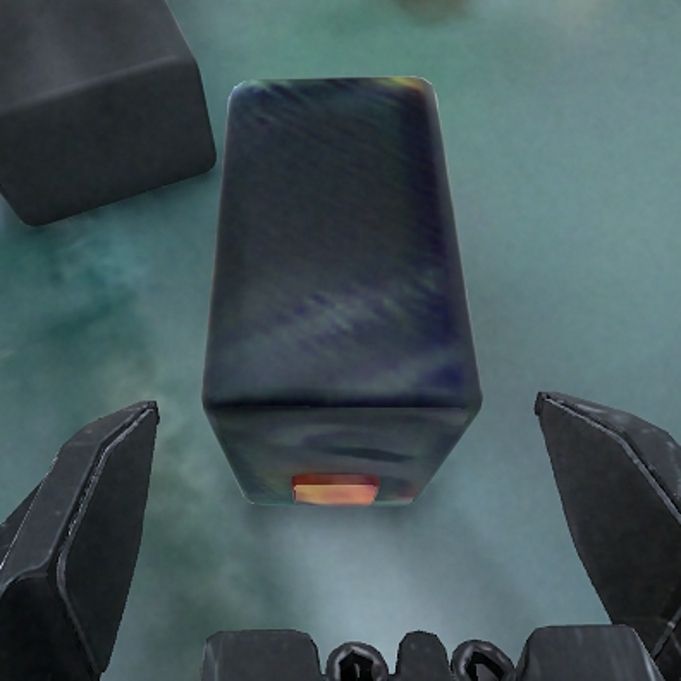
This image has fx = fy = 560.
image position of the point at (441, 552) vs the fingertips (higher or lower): Lower
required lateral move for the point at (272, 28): Left
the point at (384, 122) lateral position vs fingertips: 1 centimetre right
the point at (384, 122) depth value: 13 centimetres
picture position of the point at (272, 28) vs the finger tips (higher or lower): Higher
